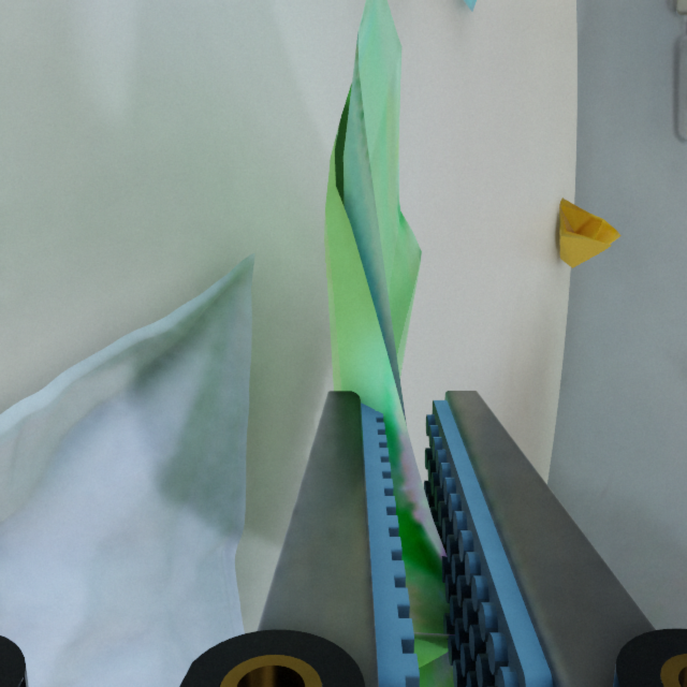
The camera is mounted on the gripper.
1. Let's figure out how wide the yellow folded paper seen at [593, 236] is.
About 1.9 inches.
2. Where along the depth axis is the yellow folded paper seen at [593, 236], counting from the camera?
About 27.6 inches.
